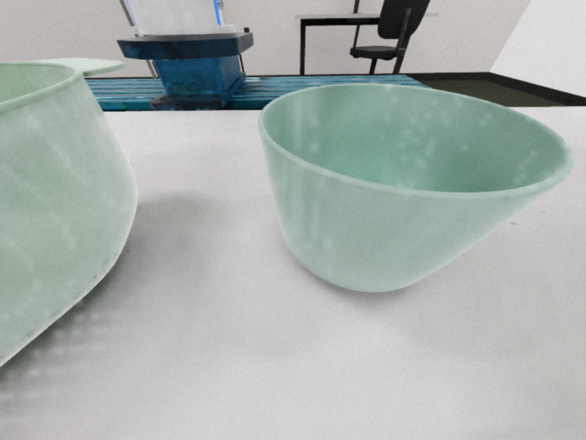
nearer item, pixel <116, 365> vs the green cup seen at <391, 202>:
the green cup seen at <391, 202>
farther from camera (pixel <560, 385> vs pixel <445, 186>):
pixel <445, 186>
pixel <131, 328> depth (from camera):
0.103 m
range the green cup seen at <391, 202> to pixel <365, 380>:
0.085 m
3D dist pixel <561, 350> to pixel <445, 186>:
0.099 m
